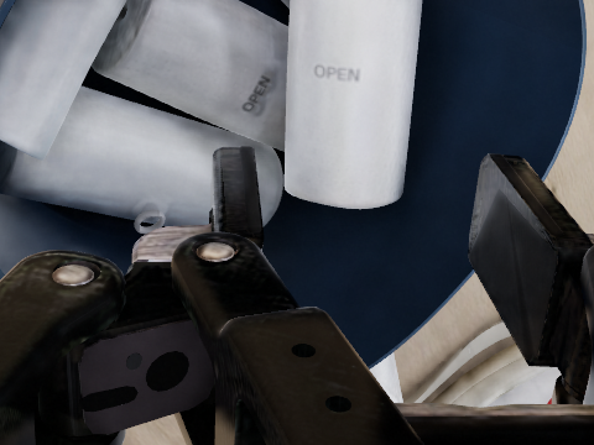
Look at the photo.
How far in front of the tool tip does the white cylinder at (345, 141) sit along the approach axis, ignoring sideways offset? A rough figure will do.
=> 7 cm from the fingertips.
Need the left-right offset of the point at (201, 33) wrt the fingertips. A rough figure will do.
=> That's 3 cm to the left.
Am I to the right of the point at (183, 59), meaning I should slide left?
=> yes
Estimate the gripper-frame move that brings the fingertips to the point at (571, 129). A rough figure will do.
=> The gripper should go 11 cm to the right, 6 cm down and 18 cm forward.
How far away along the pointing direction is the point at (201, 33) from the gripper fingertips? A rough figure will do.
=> 8 cm more.
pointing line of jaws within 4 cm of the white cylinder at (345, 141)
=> yes
